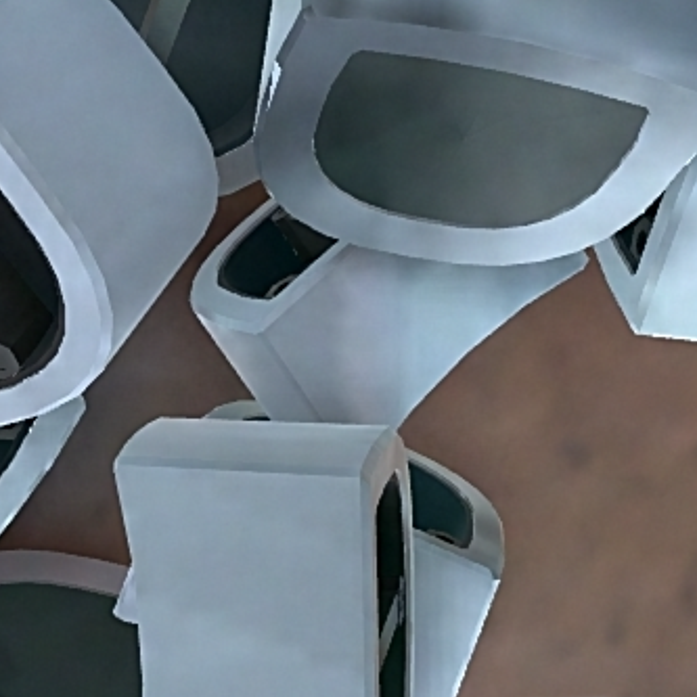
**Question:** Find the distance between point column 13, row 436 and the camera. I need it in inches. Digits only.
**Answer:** 7.2

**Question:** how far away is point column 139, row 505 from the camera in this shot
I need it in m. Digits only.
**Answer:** 0.143

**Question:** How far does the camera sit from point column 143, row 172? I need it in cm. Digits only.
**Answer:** 14.8

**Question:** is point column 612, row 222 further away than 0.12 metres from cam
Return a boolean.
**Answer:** True

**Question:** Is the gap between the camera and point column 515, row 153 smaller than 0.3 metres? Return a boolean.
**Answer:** True

